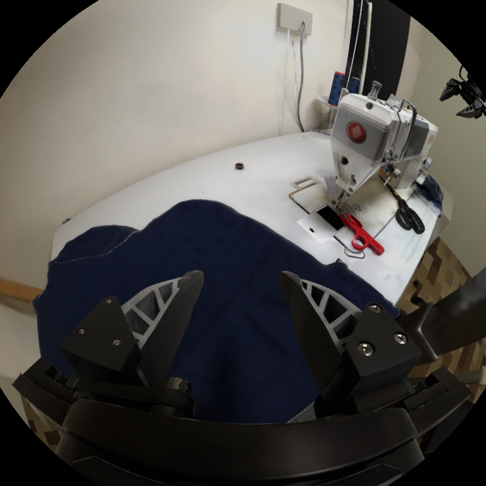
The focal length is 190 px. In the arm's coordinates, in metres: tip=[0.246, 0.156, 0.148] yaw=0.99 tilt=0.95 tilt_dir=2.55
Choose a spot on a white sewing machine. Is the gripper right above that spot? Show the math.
White sewing machine: pixel (380, 142)
Where the gripper would land: (242, 324)
Gap right in the picture ≈ 0.180 m
Gap up in the picture ≈ 0.172 m
Picture right, in the arm's axes = (cos(yaw), sin(yaw)) = (cos(0.99), sin(0.99)) = (0.549, 0.836)
Picture up, in the arm's axes = (-sin(yaw), cos(yaw)) = (-0.836, 0.549)
Move = gap right · picture right + gap up · picture up = 0.180 · (0.549, 0.836) + 0.172 · (-0.836, 0.549) = (-0.045, 0.245) m
New position = tip + move = (0.246, 0.156) + (-0.045, 0.245) = (0.201, 0.401) m
Distance to move = √((-0.045)² + 0.245²) = 0.249 m
Lined up (within 0.02 m)? 0.249 ≥ 0.02, so no
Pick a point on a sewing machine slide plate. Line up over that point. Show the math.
Sewing machine slide plate: pixel (317, 231)
Where the gripper would land: (242, 324)
Gap right in the picture ≈ 0.129 m
Gap up in the picture ≈ 0.161 m
Picture right, in the arm's axes = (cos(yaw), sin(yaw)) = (cos(0.99), sin(0.99)) = (0.549, 0.836)
Picture up, in the arm's axes = (-sin(yaw), cos(yaw)) = (-0.836, 0.549)
Move = gap right · picture right + gap up · picture up = 0.129 · (0.549, 0.836) + 0.161 · (-0.836, 0.549) = (-0.064, 0.196) m
New position = tip + move = (0.246, 0.156) + (-0.064, 0.196) = (0.182, 0.352) m
Distance to move = √((-0.064)² + 0.196²) = 0.206 m
Lined up already (within 0.02 m)? 0.206 ≥ 0.02, so no
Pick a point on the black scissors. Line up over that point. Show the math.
Black scissors: pixel (407, 226)
Where the gripper would land: (242, 324)
Gap right in the picture ≈ 0.365 m
Gap up in the picture ≈ 0.180 m
Picture right, in the arm's axes = (cos(yaw), sin(yaw)) = (cos(0.99), sin(0.99)) = (0.549, 0.836)
Picture up, in the arm's axes = (-sin(yaw), cos(yaw)) = (-0.836, 0.549)
Move = gap right · picture right + gap up · picture up = 0.365 · (0.549, 0.836) + 0.180 · (-0.836, 0.549) = (0.050, 0.404) m
New position = tip + move = (0.246, 0.156) + (0.050, 0.404) = (0.296, 0.560) m
Distance to move = √(0.050² + 0.404²) = 0.407 m
Lined up already (within 0.02 m)? 0.407 ≥ 0.02, so no
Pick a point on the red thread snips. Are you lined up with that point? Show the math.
Red thread snips: pixel (354, 222)
Where the gripper would land: (242, 324)
Gap right in the picture ≈ 0.212 m
Gap up in the picture ≈ 0.181 m
Picture right, in the arm's axes = (cos(yaw), sin(yaw)) = (cos(0.99), sin(0.99)) = (0.549, 0.836)
Picture up, in the arm's axes = (-sin(yaw), cos(yaw)) = (-0.836, 0.549)
Move = gap right · picture right + gap up · picture up = 0.212 · (0.549, 0.836) + 0.181 · (-0.836, 0.549) = (-0.035, 0.277) m
New position = tip + move = (0.246, 0.156) + (-0.035, 0.277) = (0.211, 0.433) m
Distance to move = √((-0.035)² + 0.277²) = 0.279 m
Lined up (within 0.02 m)? 0.279 ≥ 0.02, so no
